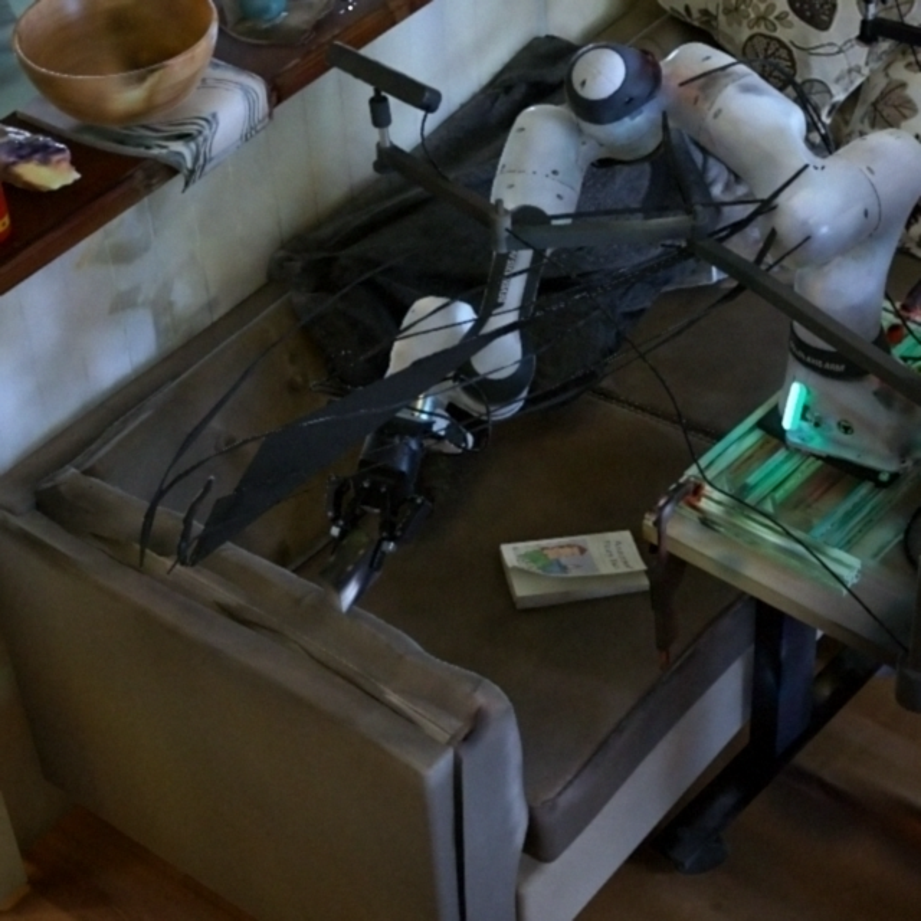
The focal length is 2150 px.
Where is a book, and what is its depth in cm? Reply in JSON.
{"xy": [579, 559], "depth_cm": 310.6}
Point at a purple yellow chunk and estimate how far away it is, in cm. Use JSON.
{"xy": [30, 163], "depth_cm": 276.2}
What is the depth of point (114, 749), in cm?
308.1
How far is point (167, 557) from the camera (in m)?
2.809
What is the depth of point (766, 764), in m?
3.283
